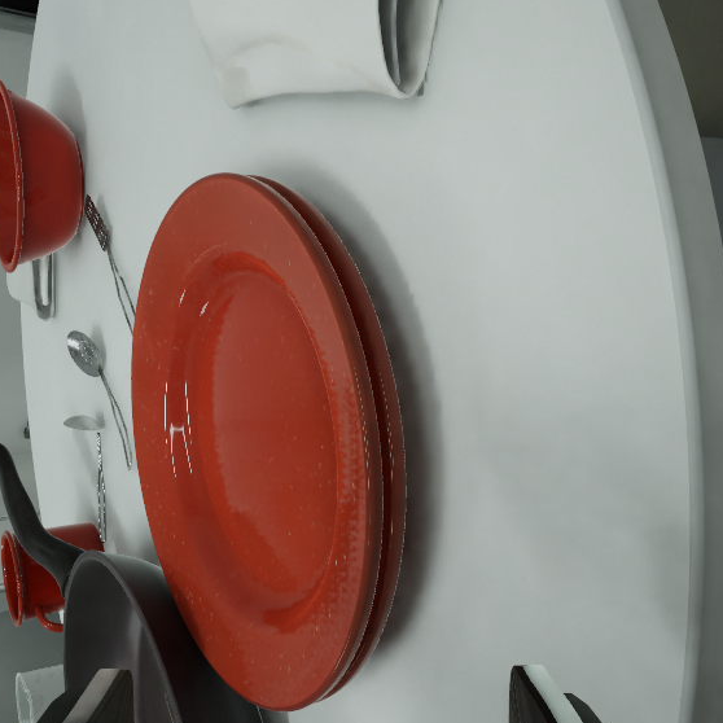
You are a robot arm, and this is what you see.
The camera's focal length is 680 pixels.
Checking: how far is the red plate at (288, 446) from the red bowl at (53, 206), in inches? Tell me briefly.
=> About 15.4 inches apart.
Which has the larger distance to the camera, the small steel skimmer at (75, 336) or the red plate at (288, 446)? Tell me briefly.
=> The small steel skimmer.
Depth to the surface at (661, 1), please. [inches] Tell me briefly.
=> About 37.3 inches.
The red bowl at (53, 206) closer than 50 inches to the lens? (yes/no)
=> yes
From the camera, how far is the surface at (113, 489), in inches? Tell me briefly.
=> Around 23.9 inches.
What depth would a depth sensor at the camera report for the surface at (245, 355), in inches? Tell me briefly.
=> Approximately 13.7 inches.
